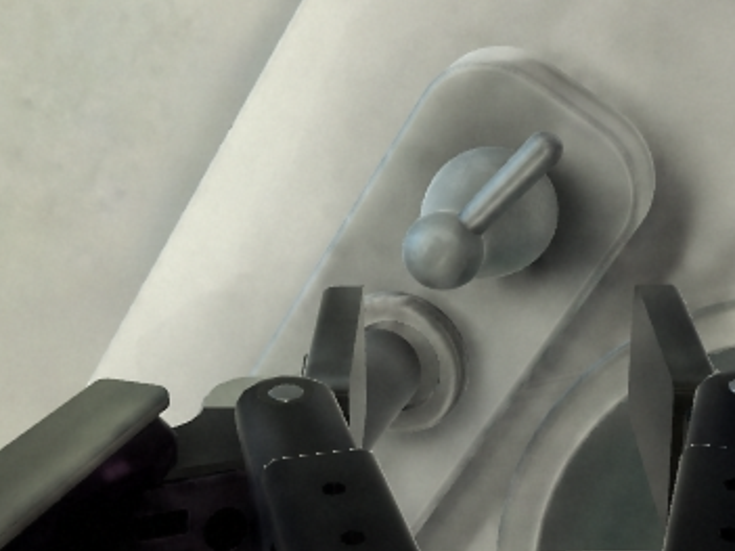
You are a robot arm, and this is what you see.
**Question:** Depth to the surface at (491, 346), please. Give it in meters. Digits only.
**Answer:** 0.317

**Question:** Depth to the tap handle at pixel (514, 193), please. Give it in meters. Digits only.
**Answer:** 0.258

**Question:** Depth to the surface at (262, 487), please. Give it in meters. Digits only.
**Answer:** 0.139

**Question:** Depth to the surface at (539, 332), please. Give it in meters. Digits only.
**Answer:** 0.312

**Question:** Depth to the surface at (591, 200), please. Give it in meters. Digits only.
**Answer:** 0.299

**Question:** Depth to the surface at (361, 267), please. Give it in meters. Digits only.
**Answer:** 0.324

